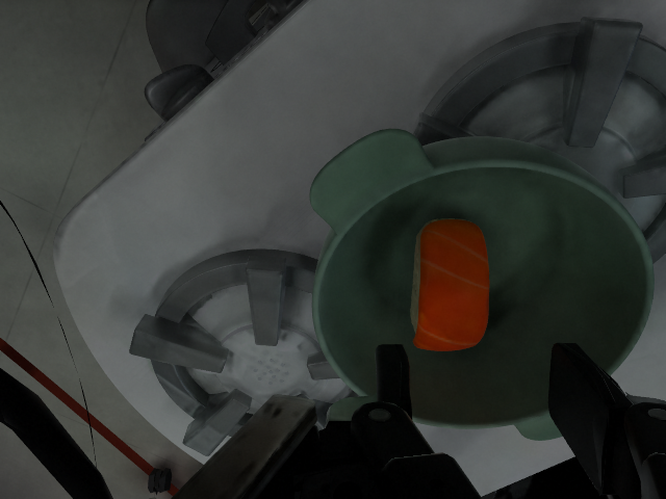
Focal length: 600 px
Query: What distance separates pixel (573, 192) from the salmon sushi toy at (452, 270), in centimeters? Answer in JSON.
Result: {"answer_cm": 5.5}
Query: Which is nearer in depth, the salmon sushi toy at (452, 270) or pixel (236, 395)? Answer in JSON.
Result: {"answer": "salmon sushi toy at (452, 270)"}
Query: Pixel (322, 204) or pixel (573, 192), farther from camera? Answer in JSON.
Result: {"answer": "pixel (573, 192)"}
